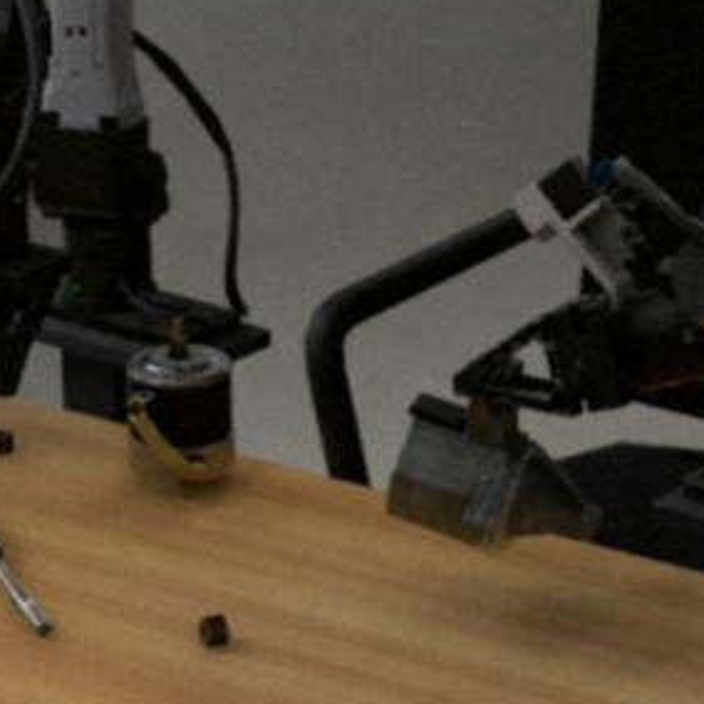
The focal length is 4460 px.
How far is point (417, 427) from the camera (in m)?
2.66
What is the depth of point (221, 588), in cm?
275.6
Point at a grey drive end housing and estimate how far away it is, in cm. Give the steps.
Location: (472, 499)
Edge pixels: (401, 441), (601, 517)
Apparent size = √((601 - 401)² + (517 - 441)²) = 214 px
Actual size ≈ 12.6 cm
Distance = focal length × actual size / apparent size = 4460 × 12.6 / 214 = 262.6 cm
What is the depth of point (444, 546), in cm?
279.8
